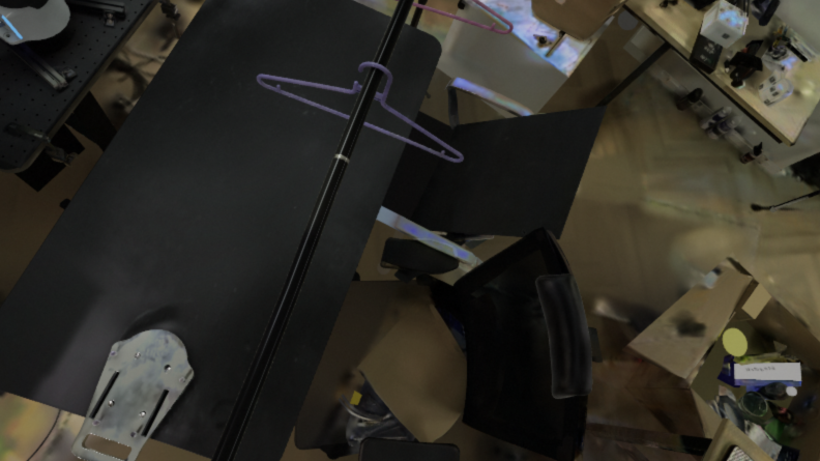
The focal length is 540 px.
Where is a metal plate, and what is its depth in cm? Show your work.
Location: (135, 383)
Opposite edges: (97, 383), (168, 413)
Apparent span = sqrt((168 - 97)^2 + (413 - 383)^2) = 77 px
Physical span ≈ 16.4 cm
Depth = focal length * physical span / apparent span = 540 * 16.4 / 77 = 115.0 cm
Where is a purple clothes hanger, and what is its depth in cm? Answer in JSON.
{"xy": [383, 96], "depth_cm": 86.1}
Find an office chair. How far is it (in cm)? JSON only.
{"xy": [507, 387], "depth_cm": 144.6}
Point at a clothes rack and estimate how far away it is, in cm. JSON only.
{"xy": [242, 415], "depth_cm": 59.5}
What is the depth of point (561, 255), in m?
1.345
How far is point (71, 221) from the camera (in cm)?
129.7
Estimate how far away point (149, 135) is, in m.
1.416
